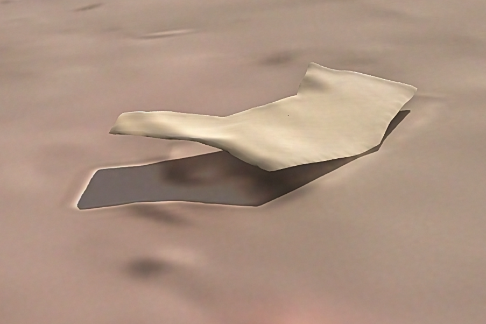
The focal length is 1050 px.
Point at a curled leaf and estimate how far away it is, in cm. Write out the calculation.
Pixel: (326, 125)
Opposite edges: (169, 139), (414, 93)
Size in pixels = sqrt((414 - 169)**2 + (139 - 93)**2) = 249 px
Real size ~ 10.0 cm
Distance = focal length * real size / size in pixels = 1050 * 10.0 / 249 = 42.2 cm
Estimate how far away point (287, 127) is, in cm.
40.7
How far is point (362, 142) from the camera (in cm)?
39.8
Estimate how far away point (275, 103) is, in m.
0.423
